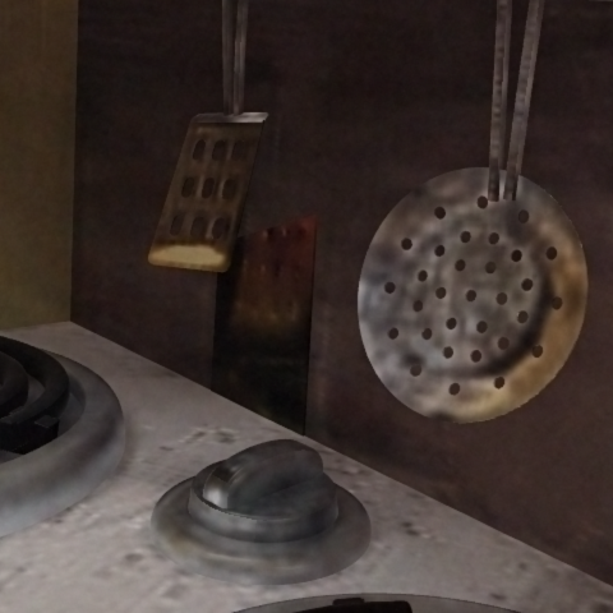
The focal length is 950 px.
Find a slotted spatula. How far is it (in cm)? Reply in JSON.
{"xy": [211, 210], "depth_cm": 23.7}
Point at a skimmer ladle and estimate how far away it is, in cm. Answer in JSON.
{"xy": [560, 275], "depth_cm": 16.7}
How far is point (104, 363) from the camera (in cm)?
34.3
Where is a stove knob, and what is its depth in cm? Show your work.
Location: (290, 475)
Endpoints: (190, 491), (337, 491)
Apparent span = 337 - 190 = 147 px
Actual span ≈ 3.6 cm
Distance = focal length × actual span / apparent span = 950 × 3.6 / 147 = 23.3 cm
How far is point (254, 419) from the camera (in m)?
0.307
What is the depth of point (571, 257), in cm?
16.5
